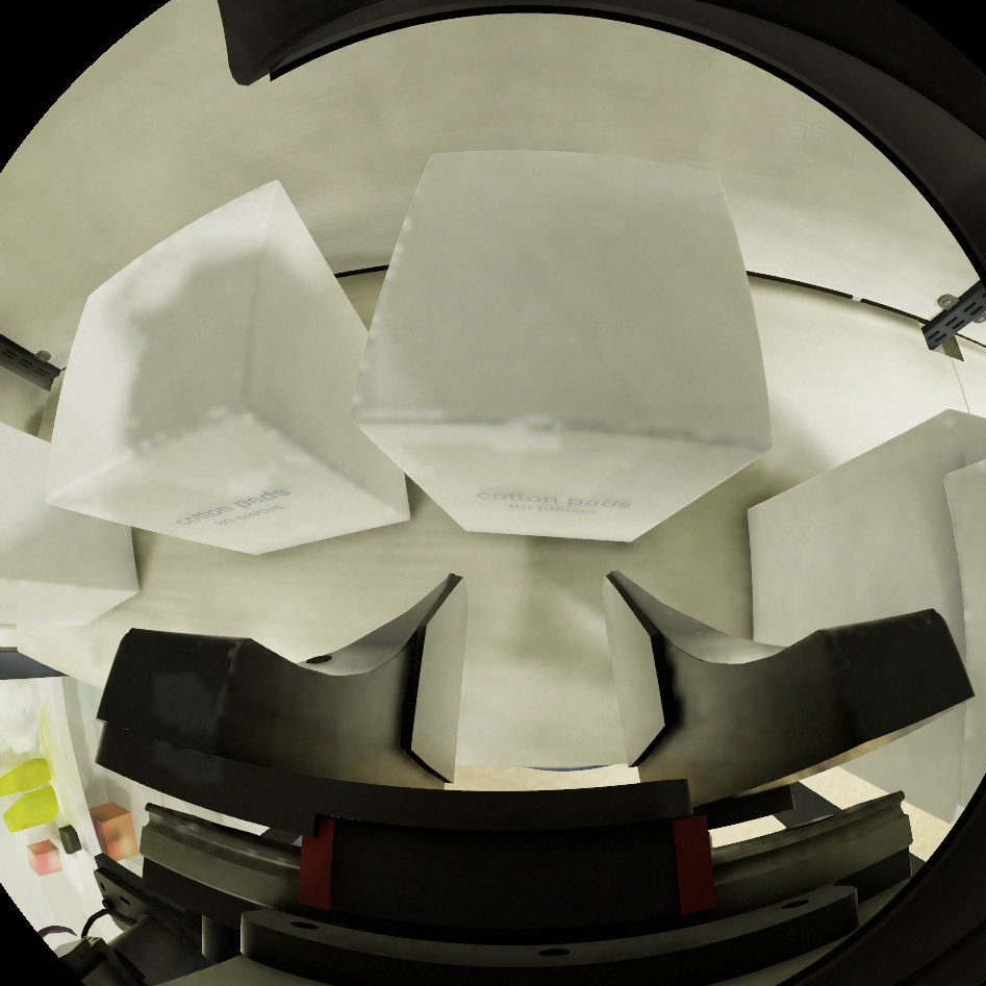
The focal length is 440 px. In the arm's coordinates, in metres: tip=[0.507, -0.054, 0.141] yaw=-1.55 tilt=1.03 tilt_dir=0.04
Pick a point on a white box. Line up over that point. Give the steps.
White box: at (523, 274)
Going straight down, the gripper lands at: (534, 580)
Gap right in the image: about 0.001 m
Gap up in the image: about 0.058 m
Image right, in the arm's axes = (cos(yaw), sin(yaw)) = (cos(-1.55), sin(-1.55)) = (0.021, -1.000)
Image up, in the arm's axes = (-sin(yaw), cos(yaw)) = (1.000, 0.021)
Move = gap right * image right + gap up * image up = 0.001 * (0.021, -1.000) + 0.058 * (1.000, 0.021) = (0.058, 0.000) m
Goal = tip + move = (0.507, -0.054) + (0.058, 0.000) = (0.565, -0.054) m
Length of the move = sqrt(0.058^2 + 0.000^2) = 0.058 m
Lined up before the move (within 0.02 m)? 0.058 >= 0.02, so no
